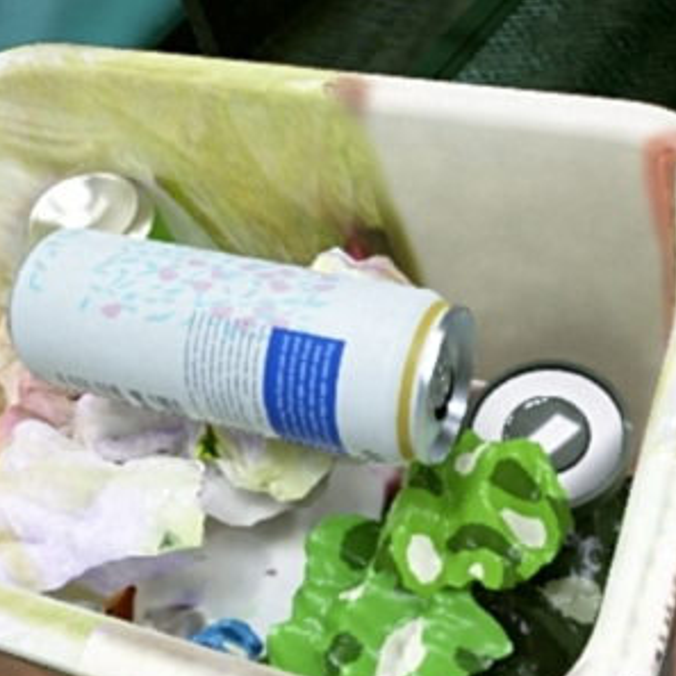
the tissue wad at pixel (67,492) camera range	13.4 inches
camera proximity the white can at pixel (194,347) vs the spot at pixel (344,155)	the white can at pixel (194,347)
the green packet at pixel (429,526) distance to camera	13.6 inches
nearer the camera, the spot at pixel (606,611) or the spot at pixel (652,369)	the spot at pixel (606,611)
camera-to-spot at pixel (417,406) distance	11.4 inches
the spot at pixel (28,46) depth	16.8 inches
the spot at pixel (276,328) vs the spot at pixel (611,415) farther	the spot at pixel (611,415)
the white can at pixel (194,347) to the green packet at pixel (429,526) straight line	4.1 inches
